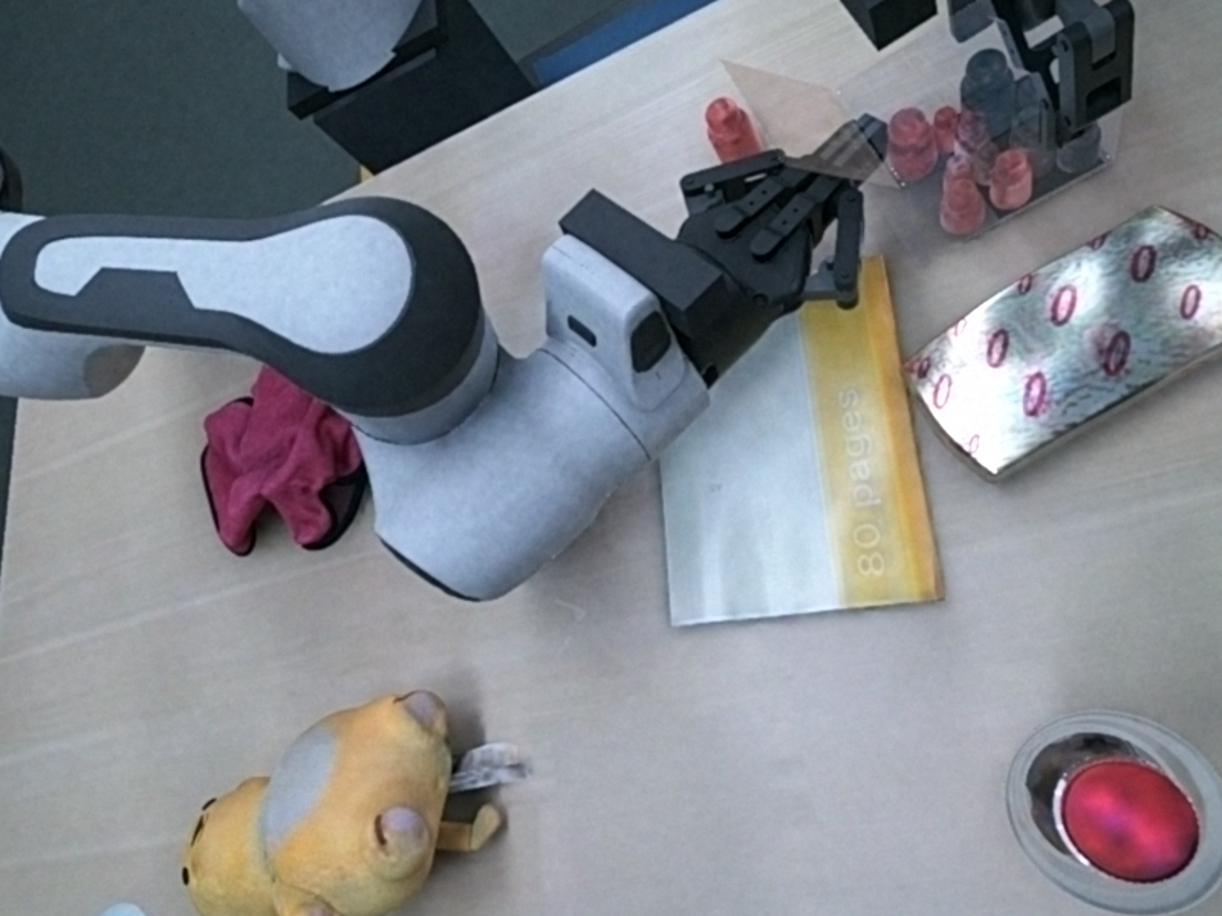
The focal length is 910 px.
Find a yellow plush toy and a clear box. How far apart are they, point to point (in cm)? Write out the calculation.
Yellow plush toy: at (366, 805), depth ≈ 51.2 cm
Clear box: at (927, 87), depth ≈ 47.5 cm
Gap in the image plane ≈ 49.1 cm
Depth gap = 51.2 - 47.5 = 3.7 cm
Straight-line distance = sqrt(gap in the image plane^2 + depth gap^2) = sqrt(49.1^2 + 3.7^2) = 49.2 cm
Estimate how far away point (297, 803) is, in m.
0.53
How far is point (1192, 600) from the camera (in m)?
0.43
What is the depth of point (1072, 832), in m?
0.23
